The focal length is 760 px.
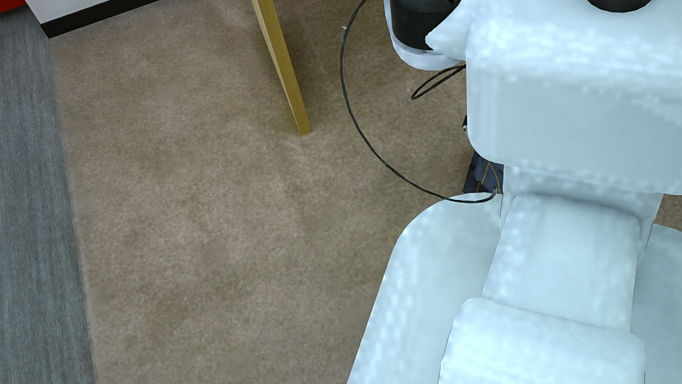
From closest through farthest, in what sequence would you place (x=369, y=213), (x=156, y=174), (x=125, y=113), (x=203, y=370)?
(x=203, y=370)
(x=369, y=213)
(x=156, y=174)
(x=125, y=113)

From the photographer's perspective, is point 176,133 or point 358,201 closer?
point 358,201

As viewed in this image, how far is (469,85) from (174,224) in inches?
39.99

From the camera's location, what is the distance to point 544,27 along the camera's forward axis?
0.79 m

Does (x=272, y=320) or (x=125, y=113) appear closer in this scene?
(x=272, y=320)

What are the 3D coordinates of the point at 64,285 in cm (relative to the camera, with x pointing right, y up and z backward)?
(-61.0, -20.7, -167.3)

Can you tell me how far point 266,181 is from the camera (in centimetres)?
174.5

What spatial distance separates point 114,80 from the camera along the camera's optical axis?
6.567 feet

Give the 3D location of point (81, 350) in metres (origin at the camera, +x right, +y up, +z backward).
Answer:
(-0.540, -0.329, -1.579)

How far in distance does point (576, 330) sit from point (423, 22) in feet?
1.25

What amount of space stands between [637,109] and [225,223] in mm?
1083

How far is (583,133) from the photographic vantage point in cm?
84.7

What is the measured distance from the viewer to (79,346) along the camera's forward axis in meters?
1.58

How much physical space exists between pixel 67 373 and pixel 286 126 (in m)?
0.73

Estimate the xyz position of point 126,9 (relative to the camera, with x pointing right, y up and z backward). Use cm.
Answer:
(-60.5, 51.4, -214.1)

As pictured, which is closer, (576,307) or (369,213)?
(576,307)

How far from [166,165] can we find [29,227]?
348 millimetres

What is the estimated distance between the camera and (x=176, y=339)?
1.56 meters

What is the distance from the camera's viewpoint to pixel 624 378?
29.10 inches

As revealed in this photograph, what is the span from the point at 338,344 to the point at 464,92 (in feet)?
2.24

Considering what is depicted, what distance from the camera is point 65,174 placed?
1.85 m

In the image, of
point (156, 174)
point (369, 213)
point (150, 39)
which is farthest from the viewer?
point (150, 39)

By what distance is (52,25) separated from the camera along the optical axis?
210.4 centimetres
